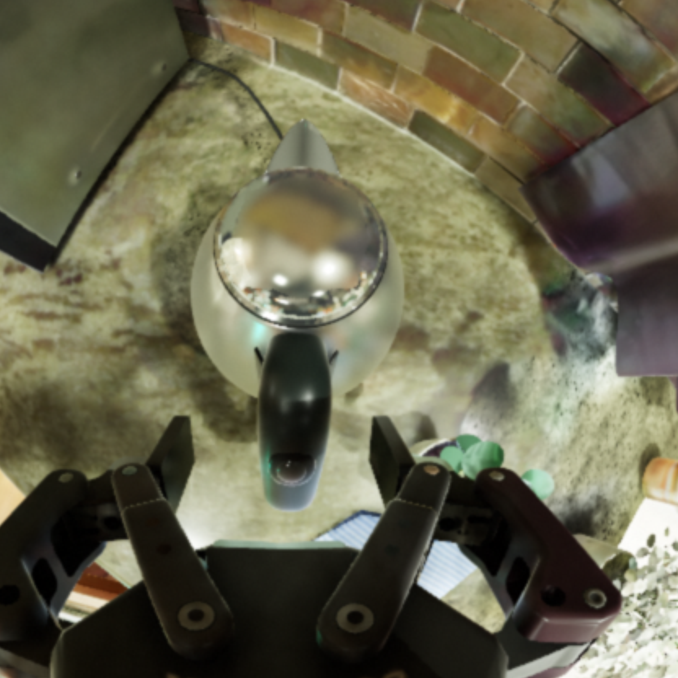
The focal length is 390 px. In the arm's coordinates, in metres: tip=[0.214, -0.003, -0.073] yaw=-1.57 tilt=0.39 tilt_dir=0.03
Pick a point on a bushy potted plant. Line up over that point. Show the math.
Bushy potted plant: at (610, 558)
Going straight down, the gripper lands at: (282, 428)
Gap right in the picture ~ 0.351 m
Gap up in the picture ~ -0.170 m
Picture right, in the arm's axes = (cos(yaw), sin(yaw)) = (cos(-1.57), sin(-1.57)) = (0.001, -1.000)
Picture up, in the arm's axes = (-sin(yaw), cos(yaw)) = (1.000, 0.001)
Move = gap right * picture right + gap up * picture up = 0.351 * (0.001, -1.000) + (-0.170) * (1.000, 0.001) = (-0.170, -0.351) m
Target = tip + move = (0.214, -0.003) + (-0.170, -0.351) = (0.044, -0.354) m
Distance to move = sqrt((-0.170)**2 + (-0.351)**2) = 0.390 m
Lined up before the move (within 0.02 m)? 0.390 >= 0.02, so no
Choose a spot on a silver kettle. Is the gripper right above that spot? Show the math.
Silver kettle: at (326, 325)
Going straight down, the gripper lands at: (282, 428)
Gap right in the picture ~ 0.019 m
Gap up in the picture ~ 0.045 m
Picture right, in the arm's axes = (cos(yaw), sin(yaw)) = (cos(-1.57), sin(-1.57)) = (0.001, -1.000)
Picture up, in the arm's axes = (-sin(yaw), cos(yaw)) = (1.000, 0.001)
Move = gap right * picture right + gap up * picture up = 0.019 * (0.001, -1.000) + 0.045 * (1.000, 0.001) = (0.045, -0.019) m
Target = tip + move = (0.214, -0.003) + (0.045, -0.019) = (0.259, -0.022) m
Distance to move = sqrt(0.045**2 + (-0.019)**2) = 0.049 m
Lined up (within 0.02 m)? 0.049 >= 0.02, so no
